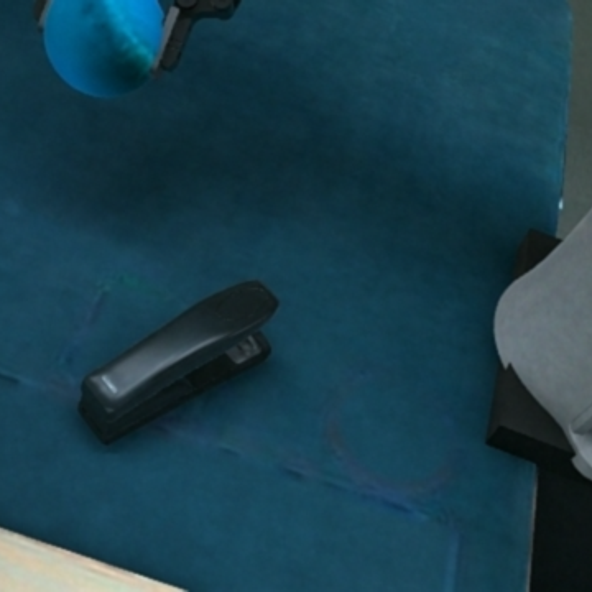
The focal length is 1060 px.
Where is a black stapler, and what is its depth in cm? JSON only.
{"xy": [165, 364], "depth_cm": 54.7}
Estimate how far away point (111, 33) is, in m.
0.55
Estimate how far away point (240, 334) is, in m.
0.56
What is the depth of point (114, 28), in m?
0.55
